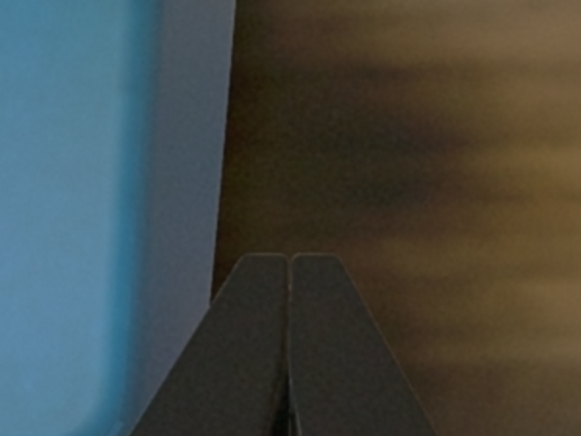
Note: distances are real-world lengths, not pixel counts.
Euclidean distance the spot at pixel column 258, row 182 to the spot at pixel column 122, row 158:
4.1 cm.
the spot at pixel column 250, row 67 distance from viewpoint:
13.7 cm.
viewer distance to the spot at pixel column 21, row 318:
9.3 cm.
